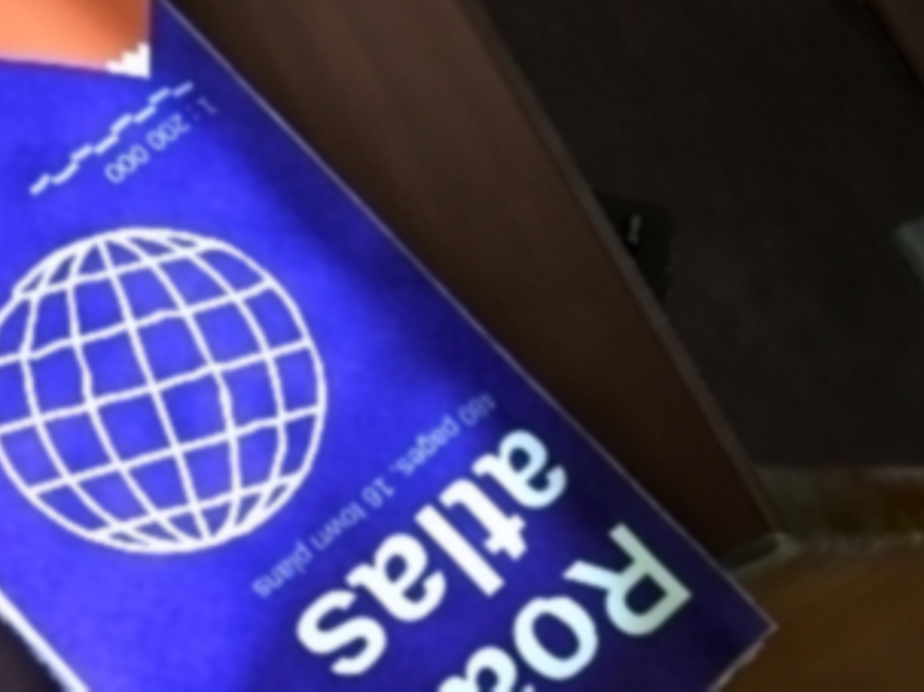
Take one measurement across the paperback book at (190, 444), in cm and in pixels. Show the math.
Physical span ≈ 10.5 cm
Edges: (6, 624), (399, 242)
Span in pixels = √((399 − 6)² + (624 − 242)²) = 548 px
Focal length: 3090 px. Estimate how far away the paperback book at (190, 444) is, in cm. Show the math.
Distance = focal length × physical span ÷ span in pixels = 3090 × 10.5 ÷ 548 = 59.2 cm
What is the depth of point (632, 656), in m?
0.55
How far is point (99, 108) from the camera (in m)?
0.58
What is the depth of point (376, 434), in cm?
55.9
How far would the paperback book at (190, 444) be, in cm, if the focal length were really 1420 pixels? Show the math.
Distance = focal length × physical span ÷ span in pixels = 1420 × 10.5 ÷ 548 = 27.2 cm
